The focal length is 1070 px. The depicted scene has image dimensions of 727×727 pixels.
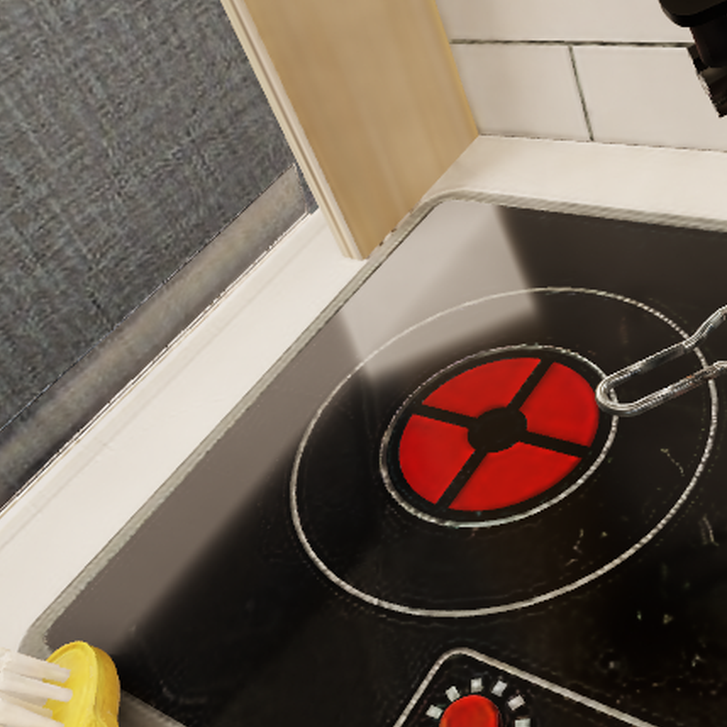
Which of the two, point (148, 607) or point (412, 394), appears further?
point (412, 394)

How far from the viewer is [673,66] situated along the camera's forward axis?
313 millimetres

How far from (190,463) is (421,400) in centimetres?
6.6

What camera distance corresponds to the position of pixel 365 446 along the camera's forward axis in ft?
0.903

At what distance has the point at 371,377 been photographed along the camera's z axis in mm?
295

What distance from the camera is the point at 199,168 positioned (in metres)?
0.450

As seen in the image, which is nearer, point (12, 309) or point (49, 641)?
point (49, 641)

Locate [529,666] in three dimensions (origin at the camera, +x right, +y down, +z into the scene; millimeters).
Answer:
(33, 60, 209)

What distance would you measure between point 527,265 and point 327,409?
0.072 m

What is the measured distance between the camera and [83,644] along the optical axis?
24.1 centimetres

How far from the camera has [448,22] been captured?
0.356 m

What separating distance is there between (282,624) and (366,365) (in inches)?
3.34

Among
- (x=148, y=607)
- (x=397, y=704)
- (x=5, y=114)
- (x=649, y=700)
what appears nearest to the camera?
(x=649, y=700)

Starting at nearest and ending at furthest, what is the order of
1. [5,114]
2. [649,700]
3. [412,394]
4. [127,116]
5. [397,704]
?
1. [649,700]
2. [397,704]
3. [412,394]
4. [5,114]
5. [127,116]

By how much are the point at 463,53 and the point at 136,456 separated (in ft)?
0.561

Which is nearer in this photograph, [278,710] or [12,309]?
[278,710]

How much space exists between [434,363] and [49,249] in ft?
0.596

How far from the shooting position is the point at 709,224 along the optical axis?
0.292 metres

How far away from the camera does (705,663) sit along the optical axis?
7.69 inches

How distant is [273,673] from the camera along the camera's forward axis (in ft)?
0.761

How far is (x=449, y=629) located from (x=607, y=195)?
0.527ft

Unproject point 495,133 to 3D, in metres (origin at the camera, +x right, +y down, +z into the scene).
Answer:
(0.047, -0.082, 0.378)

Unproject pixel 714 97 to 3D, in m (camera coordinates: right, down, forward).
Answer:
(0.062, -0.047, 0.185)
